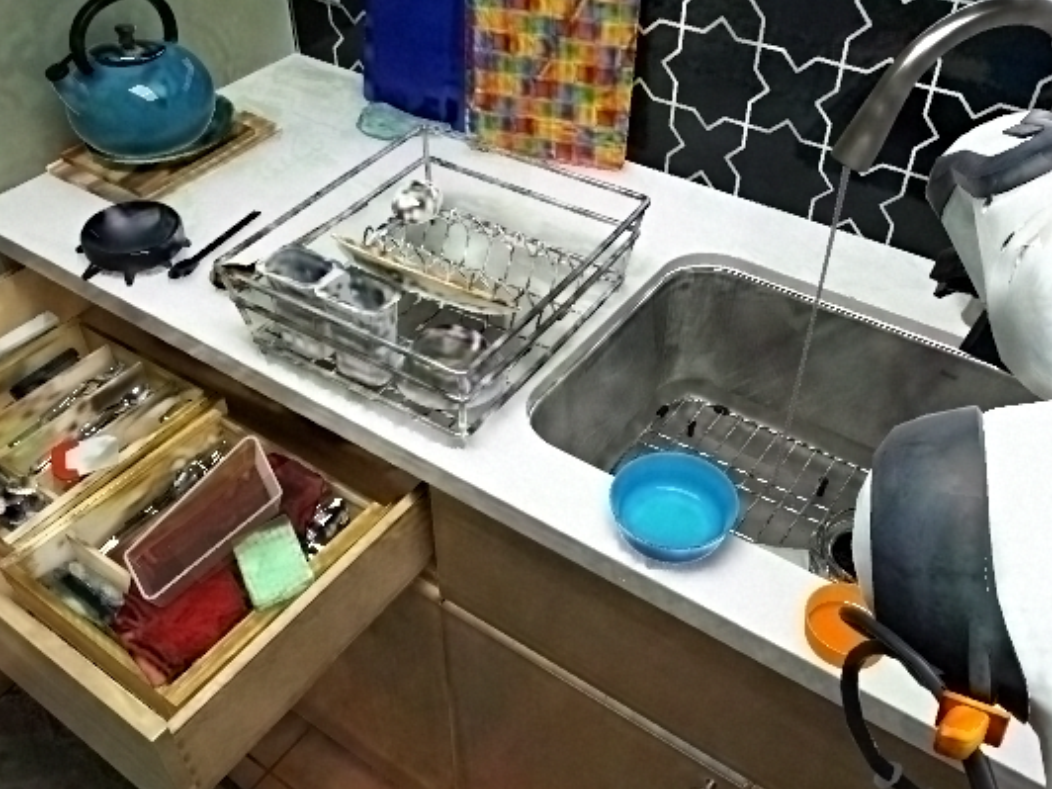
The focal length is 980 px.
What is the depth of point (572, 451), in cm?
121.4
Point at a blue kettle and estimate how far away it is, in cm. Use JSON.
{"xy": [178, 113], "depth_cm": 133.7}
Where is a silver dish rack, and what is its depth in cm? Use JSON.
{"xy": [499, 404], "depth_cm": 101.8}
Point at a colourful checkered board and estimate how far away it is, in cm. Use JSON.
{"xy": [572, 44], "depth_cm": 132.8}
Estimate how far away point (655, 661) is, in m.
0.989
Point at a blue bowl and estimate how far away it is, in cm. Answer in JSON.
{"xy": [663, 521], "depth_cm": 92.9}
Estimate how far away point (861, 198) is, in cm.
125.5
